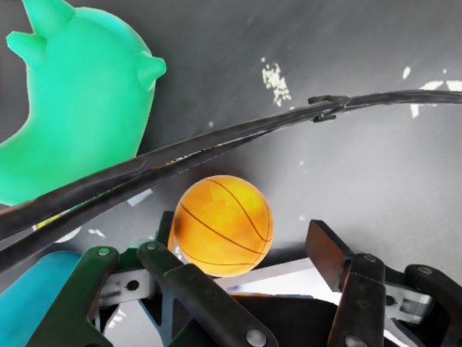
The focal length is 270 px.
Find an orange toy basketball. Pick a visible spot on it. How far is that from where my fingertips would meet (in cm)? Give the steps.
Where the fingertips would meet: at (239, 223), depth ≈ 17.1 cm
Orange toy basketball: at (231, 210), depth ≈ 14.4 cm
Forward = object depth - fingertip depth = 14.4 - 17.1 = -2.7 cm
Right of the fingertips ≈ -0.8 cm
Down from the fingertips ≈ -1.1 cm
Distance = sqrt(forward^2 + right^2 + down^2) = sqrt((-2.7)^2 + (-0.8)^2 + (-1.1)^2) = 3.0 cm
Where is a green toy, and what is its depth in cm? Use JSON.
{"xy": [92, 66], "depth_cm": 11.4}
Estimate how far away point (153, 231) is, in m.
0.209
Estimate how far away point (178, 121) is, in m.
0.186
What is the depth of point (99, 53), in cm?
11.4
